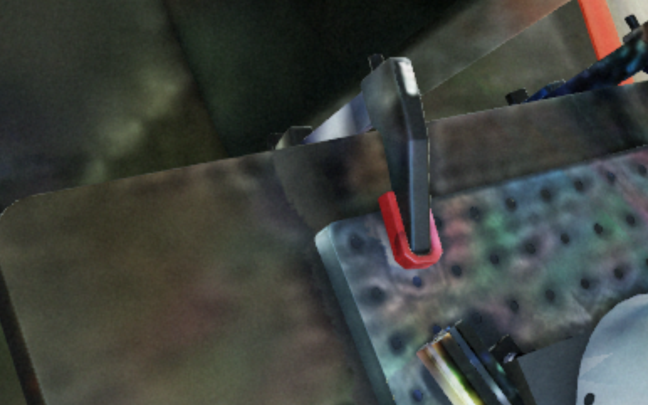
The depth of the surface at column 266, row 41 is 161 centimeters.
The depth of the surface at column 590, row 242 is 74 centimeters.
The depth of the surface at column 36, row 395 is 58 centimeters.
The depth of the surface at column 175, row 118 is 173 centimeters.
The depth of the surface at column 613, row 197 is 76 centimeters.
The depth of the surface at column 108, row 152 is 166 centimeters.
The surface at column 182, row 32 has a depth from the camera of 176 centimeters.
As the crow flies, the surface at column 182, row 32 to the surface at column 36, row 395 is 122 centimeters.
